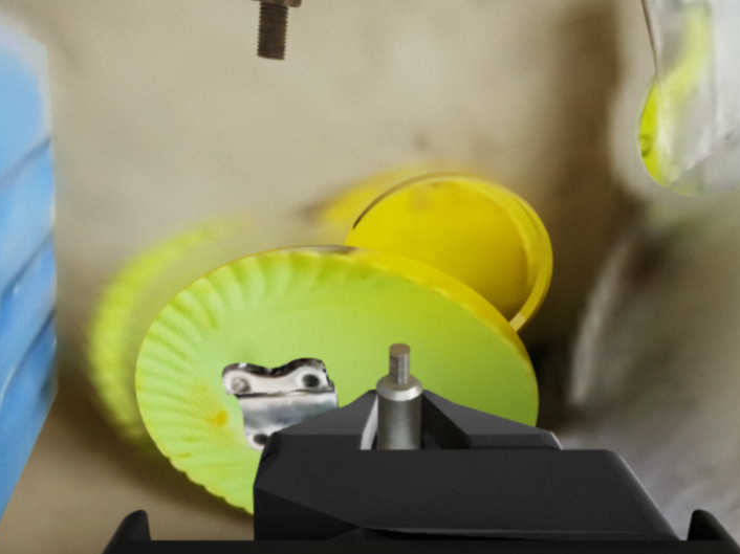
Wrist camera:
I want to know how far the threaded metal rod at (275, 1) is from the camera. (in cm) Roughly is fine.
16 cm
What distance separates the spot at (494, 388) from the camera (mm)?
229 mm
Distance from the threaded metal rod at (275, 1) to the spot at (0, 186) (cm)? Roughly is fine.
10 cm
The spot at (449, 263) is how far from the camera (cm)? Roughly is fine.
23 cm
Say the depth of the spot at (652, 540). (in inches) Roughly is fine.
3 in
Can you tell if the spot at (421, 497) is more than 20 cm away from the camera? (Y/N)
N
